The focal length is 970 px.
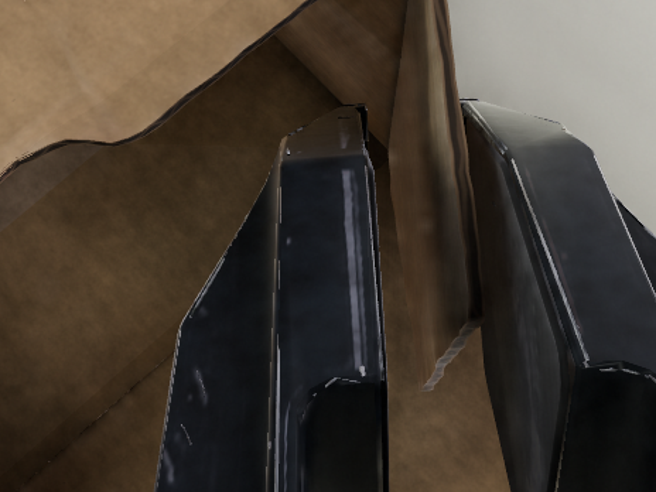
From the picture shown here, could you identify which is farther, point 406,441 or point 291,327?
point 406,441

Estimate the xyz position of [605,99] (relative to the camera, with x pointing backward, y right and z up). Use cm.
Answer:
(-15.4, 4.5, 2.4)

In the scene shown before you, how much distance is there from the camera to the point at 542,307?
69 mm

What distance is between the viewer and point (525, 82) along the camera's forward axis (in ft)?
0.51

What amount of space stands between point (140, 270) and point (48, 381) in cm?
2.0

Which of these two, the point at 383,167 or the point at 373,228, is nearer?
the point at 373,228

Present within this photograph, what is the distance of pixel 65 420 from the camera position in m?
0.14

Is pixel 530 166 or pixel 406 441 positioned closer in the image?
pixel 530 166

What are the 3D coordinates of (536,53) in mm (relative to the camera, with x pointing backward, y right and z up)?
(-157, 34, 32)

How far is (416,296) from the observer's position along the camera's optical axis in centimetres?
12.6

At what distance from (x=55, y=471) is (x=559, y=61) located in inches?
3.91

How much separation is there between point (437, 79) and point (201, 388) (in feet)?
0.12

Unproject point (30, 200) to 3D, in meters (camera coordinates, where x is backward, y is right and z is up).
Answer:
(-0.152, -0.046, 0.007)

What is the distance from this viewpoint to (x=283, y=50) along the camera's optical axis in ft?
0.51

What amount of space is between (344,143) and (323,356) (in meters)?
0.03

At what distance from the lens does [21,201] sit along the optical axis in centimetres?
15.2

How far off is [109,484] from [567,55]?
97mm

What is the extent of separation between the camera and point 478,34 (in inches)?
6.22

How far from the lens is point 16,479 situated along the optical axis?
0.14 m

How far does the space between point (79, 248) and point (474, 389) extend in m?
0.06

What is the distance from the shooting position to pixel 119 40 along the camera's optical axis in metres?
0.08
